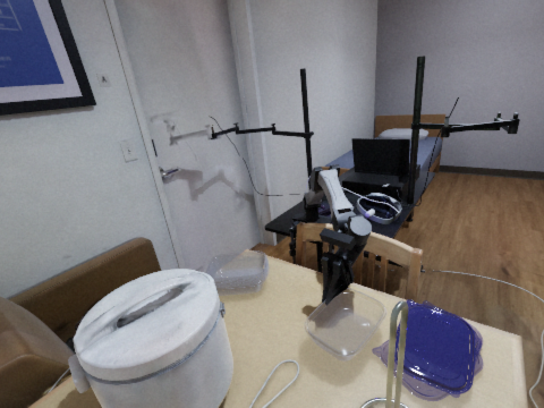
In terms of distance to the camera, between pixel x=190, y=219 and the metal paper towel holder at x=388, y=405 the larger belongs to pixel x=190, y=219.
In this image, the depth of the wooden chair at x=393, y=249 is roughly 916 mm.
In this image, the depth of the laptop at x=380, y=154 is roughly 1668 mm.
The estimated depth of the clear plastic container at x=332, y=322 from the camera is 737 mm.
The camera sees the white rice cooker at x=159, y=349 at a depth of 461 mm.
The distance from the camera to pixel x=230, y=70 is 2130 mm.
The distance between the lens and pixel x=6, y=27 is 1068 mm.
